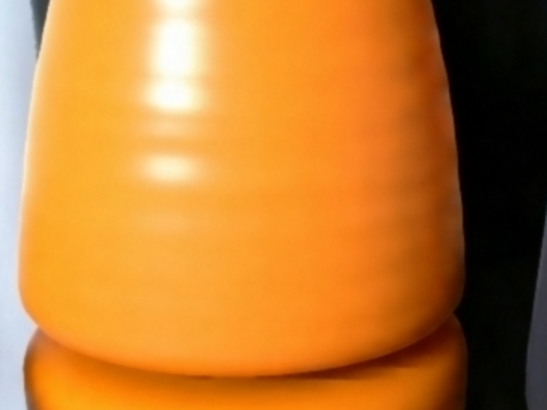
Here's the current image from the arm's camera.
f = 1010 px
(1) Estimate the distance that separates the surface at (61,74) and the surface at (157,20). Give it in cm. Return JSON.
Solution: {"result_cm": 0.9}
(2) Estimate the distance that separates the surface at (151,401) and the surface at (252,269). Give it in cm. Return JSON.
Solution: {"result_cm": 1.3}
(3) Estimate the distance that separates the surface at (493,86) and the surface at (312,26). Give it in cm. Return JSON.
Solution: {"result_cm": 3.7}
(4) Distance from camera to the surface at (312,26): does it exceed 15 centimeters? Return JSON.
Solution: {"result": false}
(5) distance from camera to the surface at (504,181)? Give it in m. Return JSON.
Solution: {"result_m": 0.101}
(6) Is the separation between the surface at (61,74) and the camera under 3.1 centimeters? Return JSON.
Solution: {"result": false}
